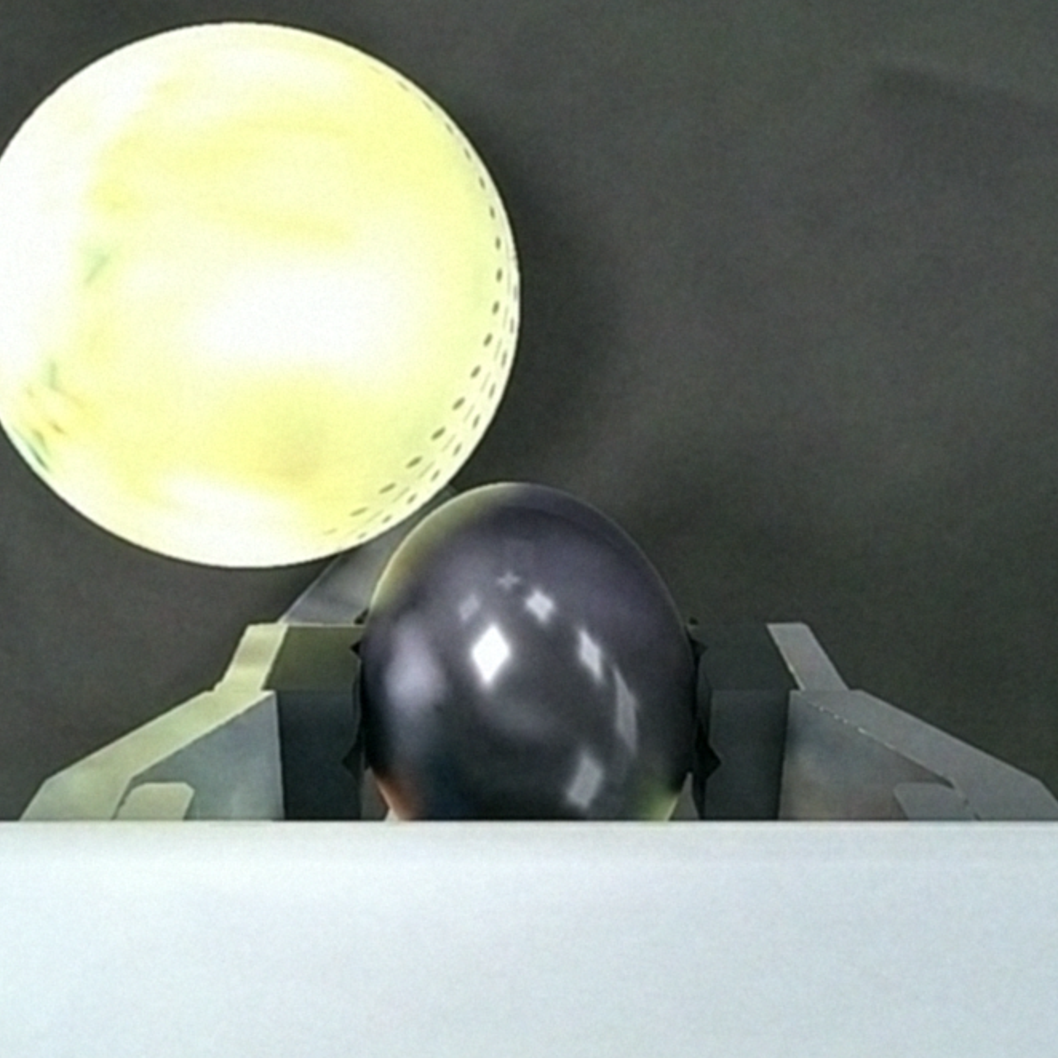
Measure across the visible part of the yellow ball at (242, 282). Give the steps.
Actual size ≈ 8.3 cm
Edges: (242, 24), (242, 567)
Size in the image = 567 - 24 = 543 px
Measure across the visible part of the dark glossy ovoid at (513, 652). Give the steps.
Actual size ≈ 3.6 cm
Edges: (359, 652), (692, 652)
Size in the image = 692 - 359 = 333 px
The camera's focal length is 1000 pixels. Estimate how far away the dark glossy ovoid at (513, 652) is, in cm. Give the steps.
Distance = focal length * actual size / size in the image = 1000 * 3.6 / 333 = 10.8 cm
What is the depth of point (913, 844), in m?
0.071
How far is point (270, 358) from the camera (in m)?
0.136
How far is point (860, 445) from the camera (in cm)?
24.2
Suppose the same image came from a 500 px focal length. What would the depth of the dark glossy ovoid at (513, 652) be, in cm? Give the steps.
Distance = focal length * actual size / size in the image = 500 * 3.6 / 333 = 5.4 cm
